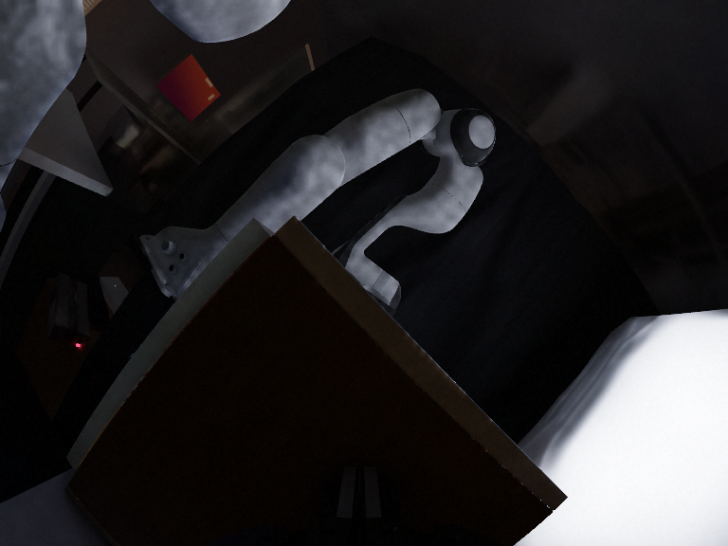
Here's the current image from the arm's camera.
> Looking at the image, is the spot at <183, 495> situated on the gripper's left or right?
left
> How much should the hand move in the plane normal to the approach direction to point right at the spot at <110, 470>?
left by 14.5 centimetres, then down by 2.3 centimetres
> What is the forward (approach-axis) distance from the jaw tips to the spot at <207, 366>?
0.6 centimetres
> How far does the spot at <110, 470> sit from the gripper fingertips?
14.7 centimetres
